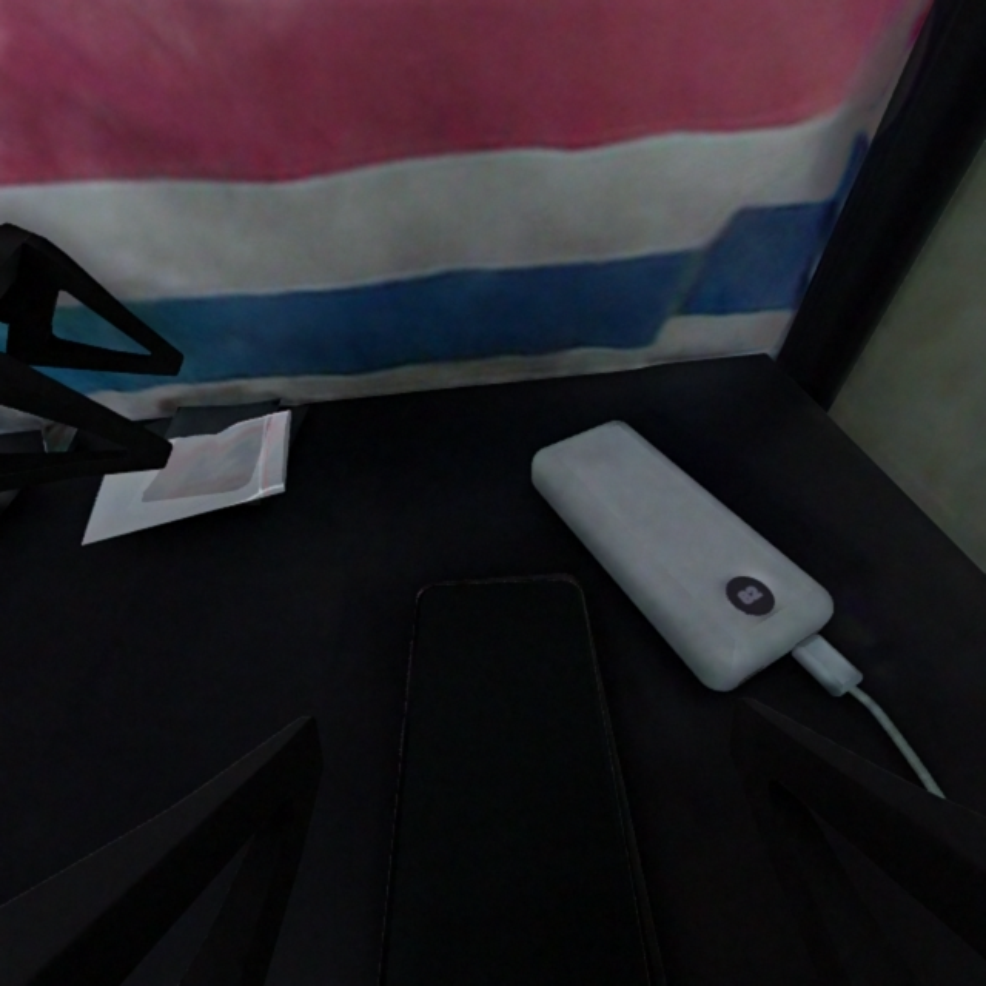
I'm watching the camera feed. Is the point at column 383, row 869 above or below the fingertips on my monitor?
Below.
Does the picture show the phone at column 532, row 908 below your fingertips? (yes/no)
Yes.
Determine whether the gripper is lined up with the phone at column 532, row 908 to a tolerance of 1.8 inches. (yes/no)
No.
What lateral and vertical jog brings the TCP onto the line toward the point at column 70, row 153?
Left: 7.7 inches; up: 6.2 inches.
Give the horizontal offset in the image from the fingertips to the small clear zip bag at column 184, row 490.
Left: 7.4 inches.
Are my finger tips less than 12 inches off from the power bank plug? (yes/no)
Yes.
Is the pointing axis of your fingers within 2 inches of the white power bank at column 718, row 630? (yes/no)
No.
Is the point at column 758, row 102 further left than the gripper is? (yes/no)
No.
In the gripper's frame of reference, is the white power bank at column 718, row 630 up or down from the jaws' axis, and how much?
Down: 1.2 inches.
